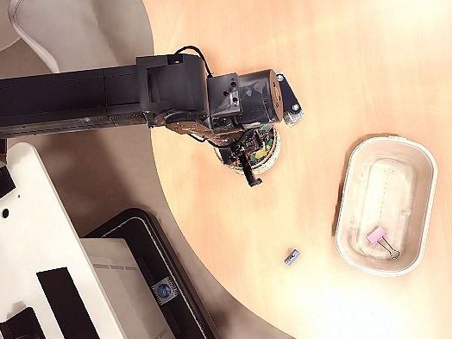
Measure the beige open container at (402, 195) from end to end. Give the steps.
Physical size ~ 19.5 cm
Edge pixels: (374, 275), (398, 137)
Apparent size = sqrt((398 - 374)**2 + (275 - 137)**2) = 140 px
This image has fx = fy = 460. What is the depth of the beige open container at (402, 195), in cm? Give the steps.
Distance = focal length * physical size / apparent size = 460 * 19.5 / 140 = 64.1 cm
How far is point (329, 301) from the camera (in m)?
0.69
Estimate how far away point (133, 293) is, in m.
1.27
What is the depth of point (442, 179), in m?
0.67
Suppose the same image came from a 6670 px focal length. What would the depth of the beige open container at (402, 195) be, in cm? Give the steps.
Distance = focal length * physical size / apparent size = 6670 * 19.5 / 140 = 929.0 cm
